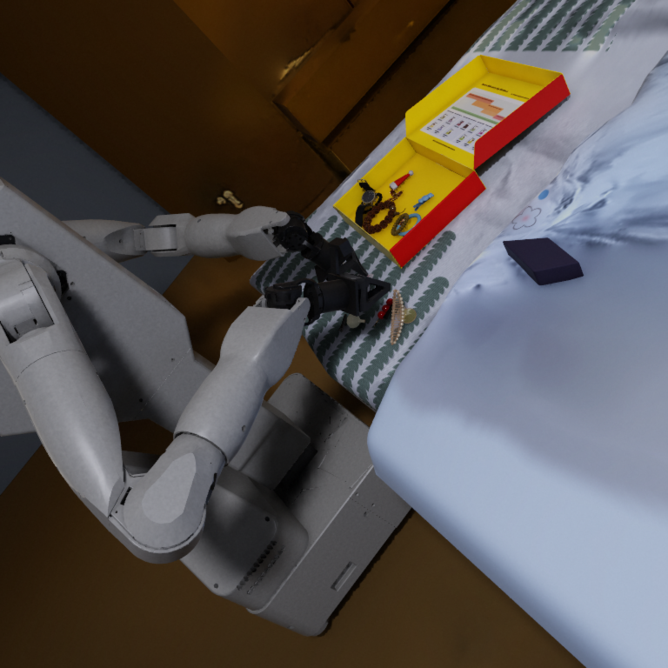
Query: Measure the straight-line distance from the black strap wristwatch located at x=371, y=194 to the yellow box located at x=476, y=123.
Result: The black strap wristwatch located at x=371, y=194 and the yellow box located at x=476, y=123 sit about 0.31 meters from each other.
Query: How far is the brown beaded bracelet located at x=369, y=217 located from the spot at x=155, y=334?
Result: Straight-line distance, the brown beaded bracelet located at x=369, y=217 to the spot at x=155, y=334: 0.63 meters.
Query: Between the dark purple block located at x=541, y=263 and the spot at x=270, y=535, what's closest to the camera?
Result: Looking at the dark purple block located at x=541, y=263 and the spot at x=270, y=535, the camera sits closer to the dark purple block located at x=541, y=263.
Query: Could you check which is nearer to the camera, the spot at x=644, y=176 or the spot at x=417, y=208?
Result: Comparing the spot at x=644, y=176 with the spot at x=417, y=208, the nearer to the camera is the spot at x=644, y=176.
Query: Compared with the spot at x=53, y=267, is the yellow box located at x=476, y=123 farther from the camera? True or false?
Result: True.
Query: Which is farther out, the spot at x=70, y=376 or the brown beaded bracelet located at x=369, y=217?
Result: Out of the spot at x=70, y=376 and the brown beaded bracelet located at x=369, y=217, the one further from the camera is the brown beaded bracelet located at x=369, y=217.
Query: From where the camera is, is the black strap wristwatch located at x=371, y=194 the more distant one compared to the spot at x=155, y=334? True or false?
Result: True.
Query: Estimate depth: the spot at x=341, y=536.
Result: The estimated depth of the spot at x=341, y=536 from the camera is 1.58 meters.
